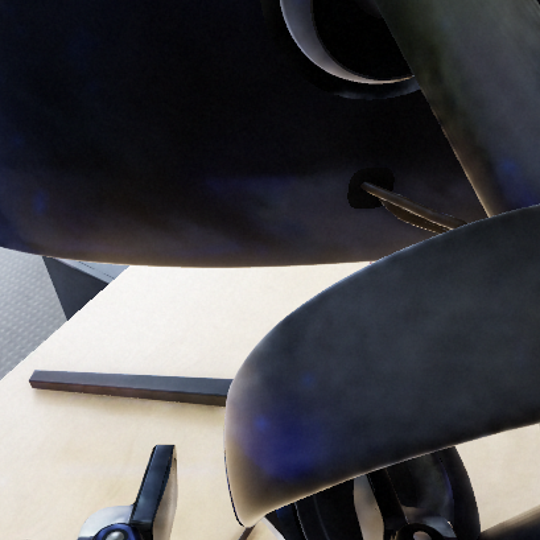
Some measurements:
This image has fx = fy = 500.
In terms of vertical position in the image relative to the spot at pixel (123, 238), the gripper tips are further down.
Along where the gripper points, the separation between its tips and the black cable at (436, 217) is 10.0 cm.
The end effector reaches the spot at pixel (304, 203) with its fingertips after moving 2.9 cm right, 7.0 cm up and 18.3 cm forward.
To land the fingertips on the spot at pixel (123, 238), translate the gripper 10.2 cm left, 4.1 cm up and 22.1 cm forward.
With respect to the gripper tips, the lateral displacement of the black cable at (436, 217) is 8.8 cm right.
